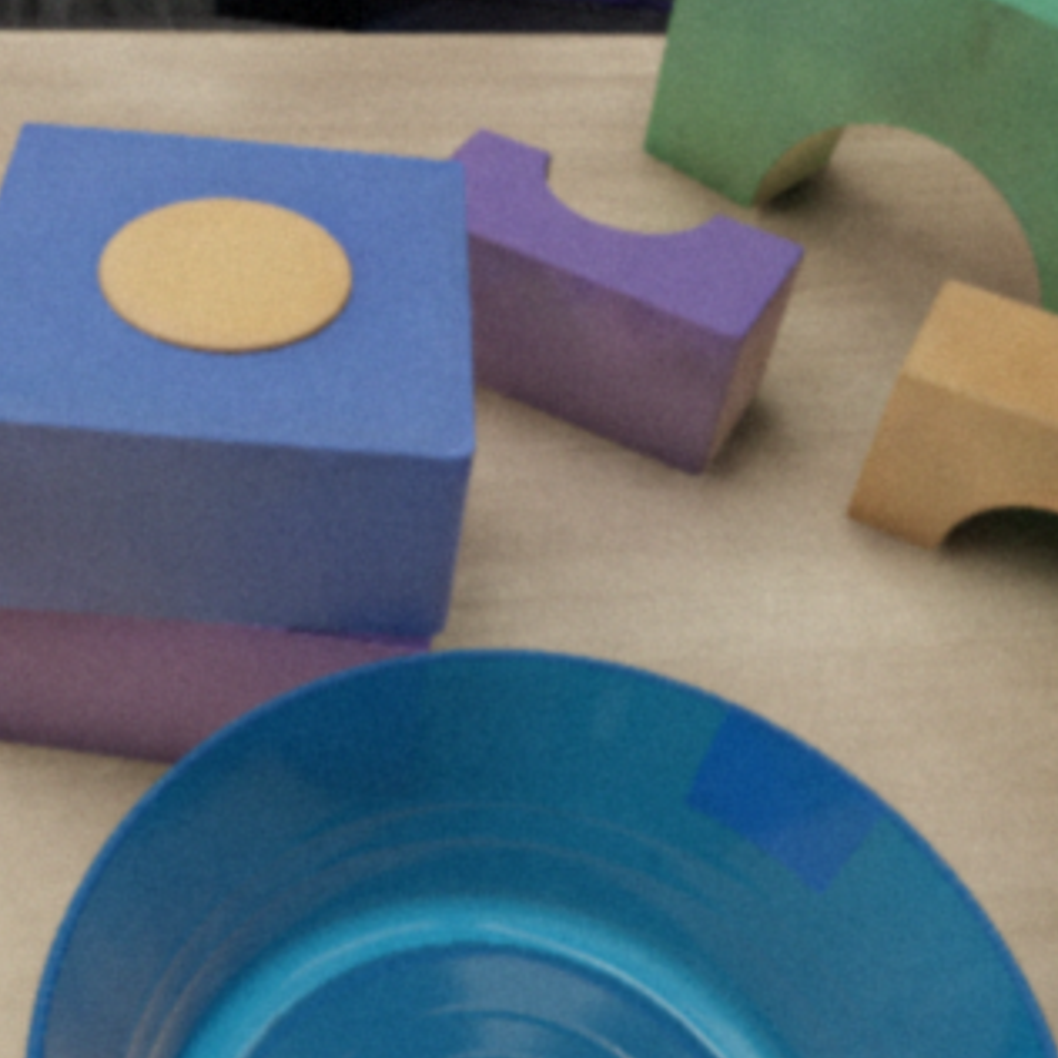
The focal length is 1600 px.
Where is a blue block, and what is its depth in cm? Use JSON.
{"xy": [98, 503], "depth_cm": 22.5}
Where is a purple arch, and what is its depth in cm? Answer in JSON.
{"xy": [677, 376], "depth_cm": 31.7}
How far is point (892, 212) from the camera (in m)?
0.412
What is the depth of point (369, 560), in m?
0.232
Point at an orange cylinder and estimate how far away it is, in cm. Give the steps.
Pixel: (292, 269)
Edge pixels: (97, 276), (351, 276)
Apparent size = 351 - 97 = 254 px
Actual size ≈ 3.8 cm
Depth = focal length * actual size / apparent size = 1600 * 3.8 / 254 = 23.9 cm
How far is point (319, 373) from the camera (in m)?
0.229
